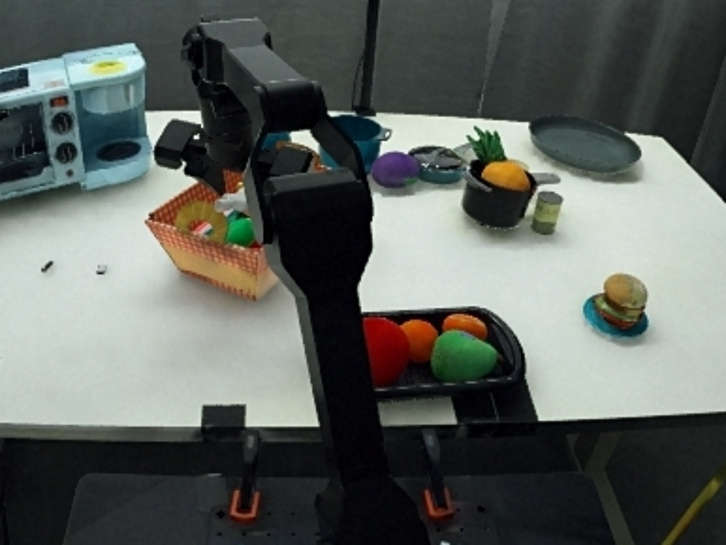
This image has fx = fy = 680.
Which is closer to the camera if you compare the dark grey oval dish at [563, 143] and the toy hamburger at [621, 292]?
toy hamburger

What's the as-the-crow-flies distance from the dark grey oval dish at [563, 143] to the spot at pixel [597, 512], in cm?
93.2

What's the distance from my viewpoint to the black pot at [501, 202], in cm?
106.1

From where the camera is, is the spot at pixel [670, 106] the more distant one compared to the spot at pixel [706, 271]? Answer yes or no.
Yes.

Of the light blue toaster oven at [55, 119] and the spot at pixel [190, 376], which sits deeper in the scene?
light blue toaster oven at [55, 119]

